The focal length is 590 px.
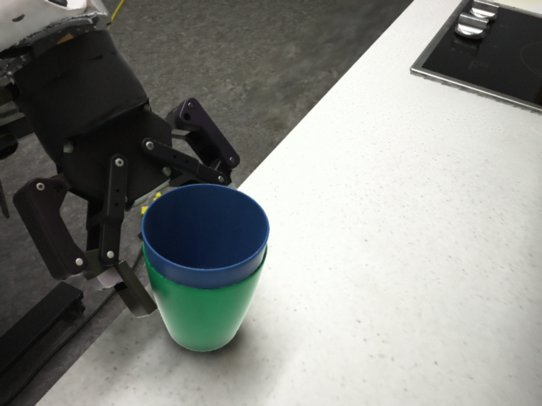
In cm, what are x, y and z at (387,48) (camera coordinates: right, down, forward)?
(15.6, -20.8, 79.4)

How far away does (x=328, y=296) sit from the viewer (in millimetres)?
453

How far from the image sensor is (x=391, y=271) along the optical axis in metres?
0.480

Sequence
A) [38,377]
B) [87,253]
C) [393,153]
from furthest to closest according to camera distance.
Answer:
[38,377] > [393,153] > [87,253]

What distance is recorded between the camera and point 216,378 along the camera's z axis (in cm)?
39.0

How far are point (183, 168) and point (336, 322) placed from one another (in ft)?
0.523

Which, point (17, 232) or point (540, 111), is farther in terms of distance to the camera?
point (17, 232)

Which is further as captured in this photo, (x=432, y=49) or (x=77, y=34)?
(x=432, y=49)

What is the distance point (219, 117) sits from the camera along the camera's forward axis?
87.71 inches

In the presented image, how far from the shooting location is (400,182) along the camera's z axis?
1.873 feet

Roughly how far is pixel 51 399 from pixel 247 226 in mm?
163

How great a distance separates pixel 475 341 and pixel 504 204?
177 millimetres

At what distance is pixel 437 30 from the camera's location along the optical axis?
855 millimetres

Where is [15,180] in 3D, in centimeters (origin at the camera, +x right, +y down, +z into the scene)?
(-79.8, -7.2, 184.6)

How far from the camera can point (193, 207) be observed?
39.6 cm

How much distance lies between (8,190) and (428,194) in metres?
1.566

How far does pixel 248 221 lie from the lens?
0.392m
